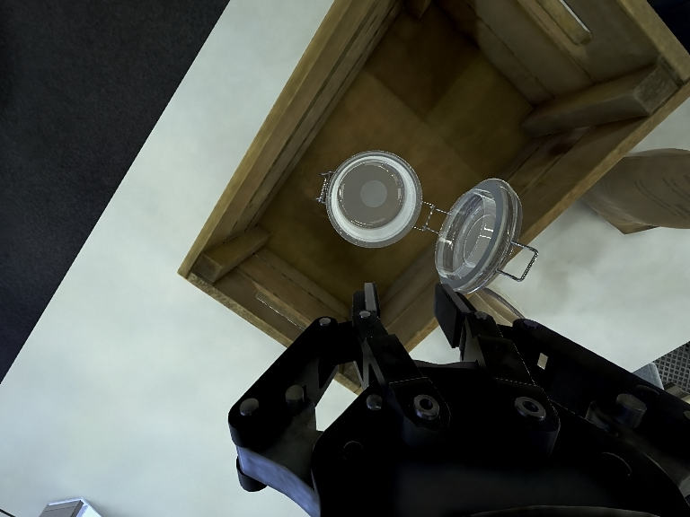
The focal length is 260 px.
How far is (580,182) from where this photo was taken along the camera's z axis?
0.618 ft

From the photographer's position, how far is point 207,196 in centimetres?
34.8

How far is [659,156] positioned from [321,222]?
0.324 metres

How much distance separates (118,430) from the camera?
515mm

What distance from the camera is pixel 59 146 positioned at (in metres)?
1.054

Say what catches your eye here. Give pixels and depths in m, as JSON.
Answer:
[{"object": "clear glass jar", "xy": [368, 196], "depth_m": 0.322}]

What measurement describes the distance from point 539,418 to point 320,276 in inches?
12.61

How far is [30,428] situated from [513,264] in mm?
965

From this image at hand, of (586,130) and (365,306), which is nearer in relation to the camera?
(365,306)

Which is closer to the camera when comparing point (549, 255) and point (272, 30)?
point (272, 30)

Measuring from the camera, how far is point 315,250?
35.8 centimetres

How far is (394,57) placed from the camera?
0.279 meters

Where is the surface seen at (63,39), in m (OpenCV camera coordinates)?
(-1.023, -0.794, 0.929)

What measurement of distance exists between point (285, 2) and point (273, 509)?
892 mm

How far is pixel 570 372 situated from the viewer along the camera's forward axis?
9.1 cm

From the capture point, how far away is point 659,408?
0.234 ft

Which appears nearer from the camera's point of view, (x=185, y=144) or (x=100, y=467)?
(x=185, y=144)

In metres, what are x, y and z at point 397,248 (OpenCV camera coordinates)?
(0.072, -0.014, 0.350)
